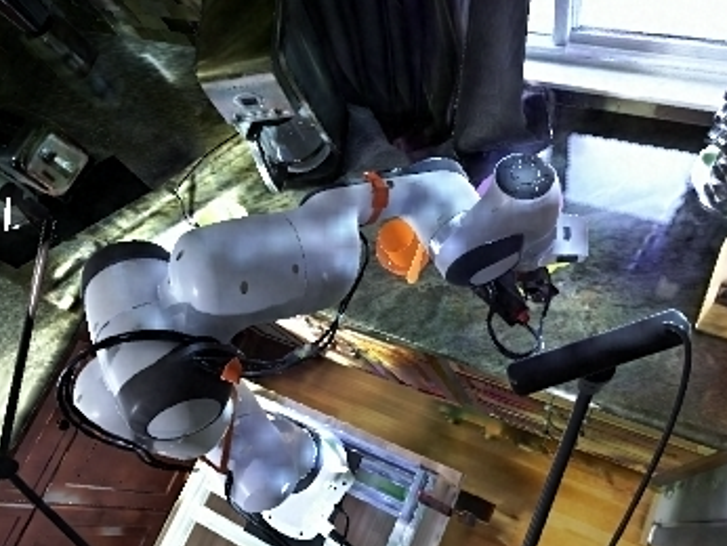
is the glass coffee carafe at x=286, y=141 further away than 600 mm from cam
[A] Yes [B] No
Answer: A
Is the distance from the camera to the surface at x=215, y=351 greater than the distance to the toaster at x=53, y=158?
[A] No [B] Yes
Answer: A
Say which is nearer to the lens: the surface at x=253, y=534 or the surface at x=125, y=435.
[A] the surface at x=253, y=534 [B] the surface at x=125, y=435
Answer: B
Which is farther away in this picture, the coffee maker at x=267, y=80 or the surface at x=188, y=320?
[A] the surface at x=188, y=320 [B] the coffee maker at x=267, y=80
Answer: B
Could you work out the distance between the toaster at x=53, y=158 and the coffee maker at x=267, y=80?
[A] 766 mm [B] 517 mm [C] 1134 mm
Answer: A
